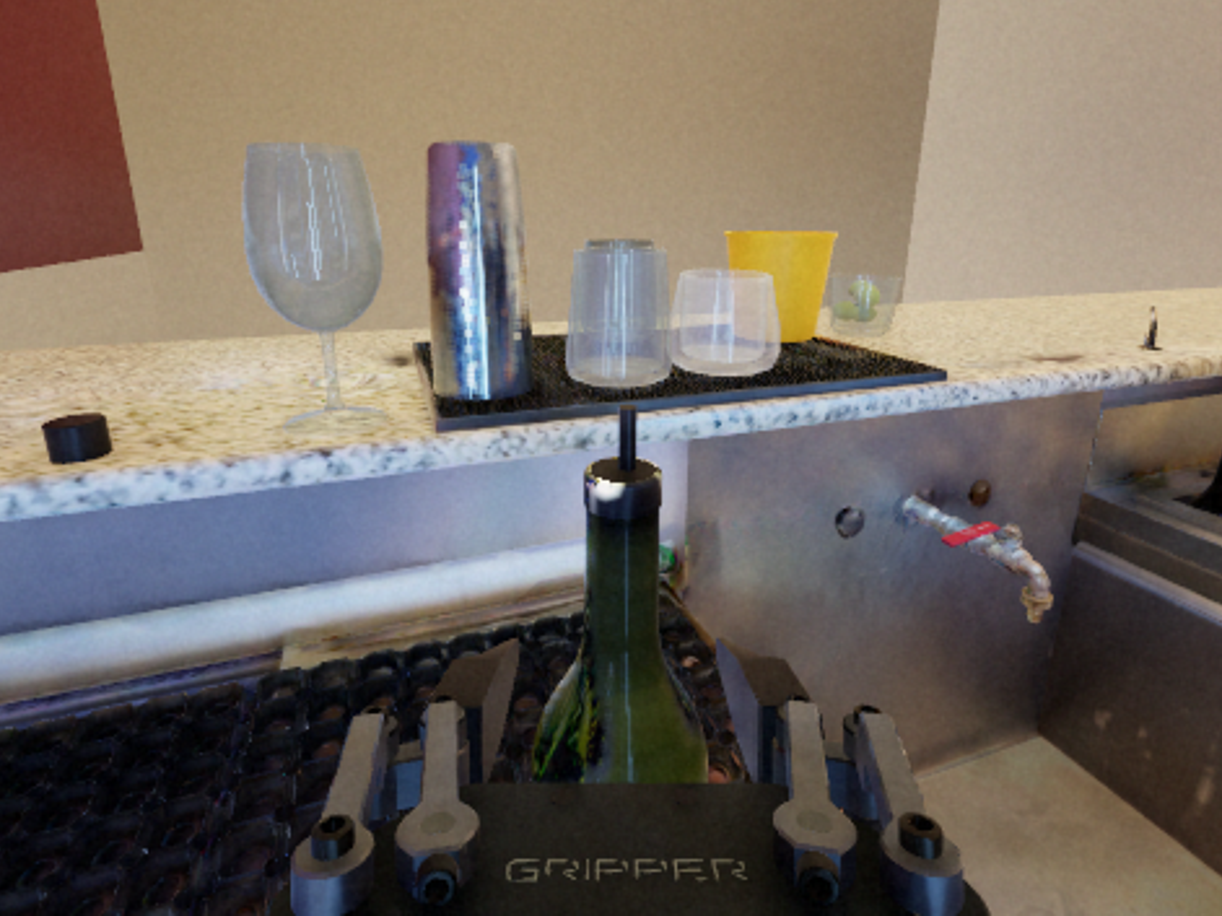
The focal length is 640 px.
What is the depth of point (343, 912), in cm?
8.0
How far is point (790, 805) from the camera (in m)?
0.092
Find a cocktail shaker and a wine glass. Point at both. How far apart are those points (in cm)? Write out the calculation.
Cocktail shaker: at (478, 180), depth ≈ 44.2 cm
Wine glass: at (307, 268), depth ≈ 39.5 cm
Offset across the image ≈ 11.9 cm
Depth offset = 44.2 - 39.5 = 4.7 cm
Total distance = sqrt(offset across the image^2 + depth offset^2) = sqrt(11.9^2 + 4.7^2) = 12.8 cm
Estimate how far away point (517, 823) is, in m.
0.098
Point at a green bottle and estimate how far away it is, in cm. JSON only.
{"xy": [657, 740], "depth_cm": 22.8}
